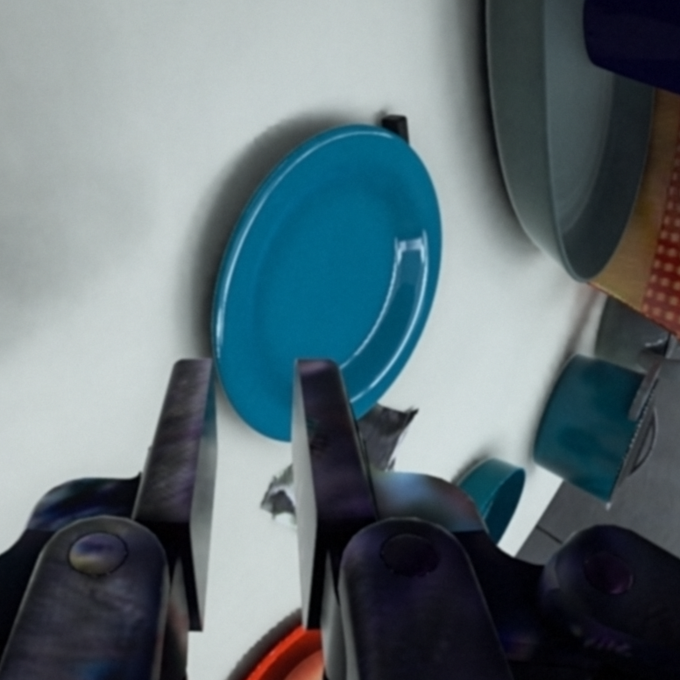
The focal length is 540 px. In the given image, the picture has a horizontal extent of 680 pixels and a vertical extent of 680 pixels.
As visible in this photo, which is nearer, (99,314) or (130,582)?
(130,582)

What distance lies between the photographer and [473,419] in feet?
0.993

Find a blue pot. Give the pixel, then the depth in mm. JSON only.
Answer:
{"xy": [595, 407], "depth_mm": 395}

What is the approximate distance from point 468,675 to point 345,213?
13.8 centimetres

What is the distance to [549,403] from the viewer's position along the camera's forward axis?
1.368 feet

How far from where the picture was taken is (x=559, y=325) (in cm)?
38.6

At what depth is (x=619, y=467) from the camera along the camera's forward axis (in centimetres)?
37.8

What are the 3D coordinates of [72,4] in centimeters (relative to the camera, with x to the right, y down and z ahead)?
(-5.0, -6.6, 8.1)

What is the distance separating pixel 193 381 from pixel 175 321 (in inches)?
2.27

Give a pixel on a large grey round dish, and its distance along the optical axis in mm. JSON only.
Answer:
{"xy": [573, 116], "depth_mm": 280}

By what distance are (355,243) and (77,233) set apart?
0.088 metres

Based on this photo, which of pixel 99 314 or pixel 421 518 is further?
pixel 99 314

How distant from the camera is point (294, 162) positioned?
0.124m

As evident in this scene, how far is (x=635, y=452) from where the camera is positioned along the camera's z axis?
387 mm

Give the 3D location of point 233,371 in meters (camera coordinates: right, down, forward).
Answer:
(-0.026, 0.008, 0.132)

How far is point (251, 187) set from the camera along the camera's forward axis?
13.1 cm

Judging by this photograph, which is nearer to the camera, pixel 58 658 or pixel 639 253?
pixel 58 658

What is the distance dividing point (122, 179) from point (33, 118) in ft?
0.079

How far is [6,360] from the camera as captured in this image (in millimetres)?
96

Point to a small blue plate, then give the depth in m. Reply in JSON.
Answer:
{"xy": [365, 308], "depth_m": 0.180}
